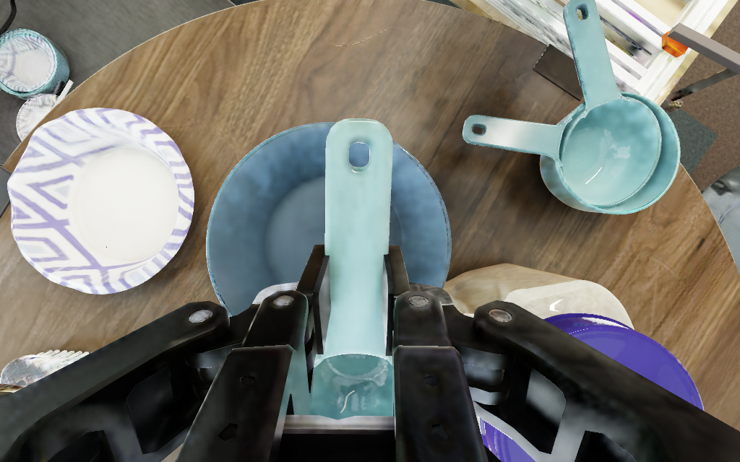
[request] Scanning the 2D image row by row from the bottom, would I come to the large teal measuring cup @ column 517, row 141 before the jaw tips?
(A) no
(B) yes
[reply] (A)
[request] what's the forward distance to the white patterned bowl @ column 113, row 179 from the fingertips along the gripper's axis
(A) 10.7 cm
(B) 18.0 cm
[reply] (B)
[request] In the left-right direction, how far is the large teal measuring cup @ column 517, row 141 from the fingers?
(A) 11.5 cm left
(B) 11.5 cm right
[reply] (B)
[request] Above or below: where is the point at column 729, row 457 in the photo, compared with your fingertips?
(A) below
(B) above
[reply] (A)
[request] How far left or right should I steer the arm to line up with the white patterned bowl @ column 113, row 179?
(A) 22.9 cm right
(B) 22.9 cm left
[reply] (B)
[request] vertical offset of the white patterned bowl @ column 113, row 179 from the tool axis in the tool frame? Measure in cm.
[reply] 0.1 cm up
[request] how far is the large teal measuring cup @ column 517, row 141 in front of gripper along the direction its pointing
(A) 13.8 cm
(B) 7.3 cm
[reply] (A)
